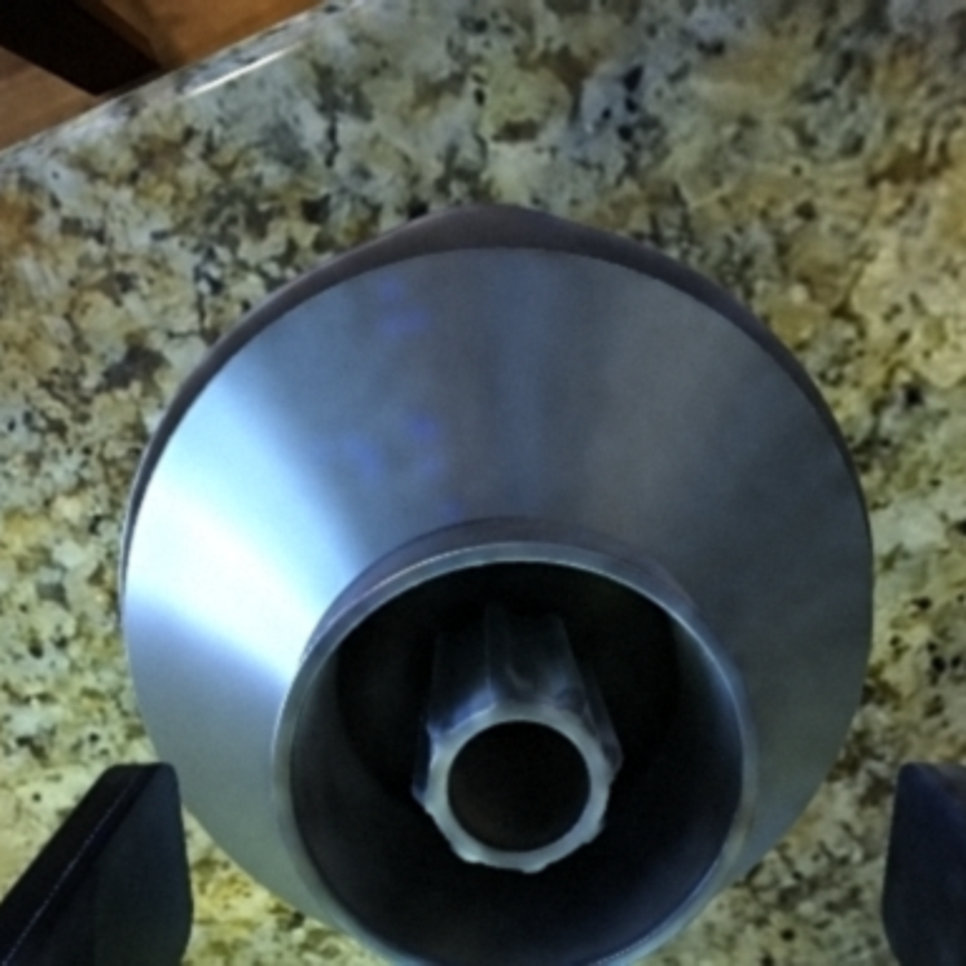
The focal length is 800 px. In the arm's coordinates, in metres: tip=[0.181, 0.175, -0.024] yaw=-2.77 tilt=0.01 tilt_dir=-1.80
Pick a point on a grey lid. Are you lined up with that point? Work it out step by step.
Grey lid: at (549, 511)
Going straight down, the gripper lands at: (526, 705)
Gap right in the image ≈ 0.002 m
Gap up in the image ≈ 0.033 m
Image right, in the arm's axes = (cos(yaw), sin(yaw)) = (cos(-2.77), sin(-2.77)) = (-0.932, -0.363)
Image up, in the arm's axes = (-sin(yaw), cos(yaw)) = (0.363, -0.932)
Move = gap right * image right + gap up * image up = 0.002 * (-0.932, -0.363) + 0.033 * (0.363, -0.932) = (0.010, -0.031) m
New position = tip + move = (0.181, 0.175) + (0.010, -0.031) = (0.191, 0.144) m
Distance to move = sqrt(0.010^2 + (-0.031)^2) = 0.033 m
Lined up (within 0.02 m)? 0.033 >= 0.02, so no
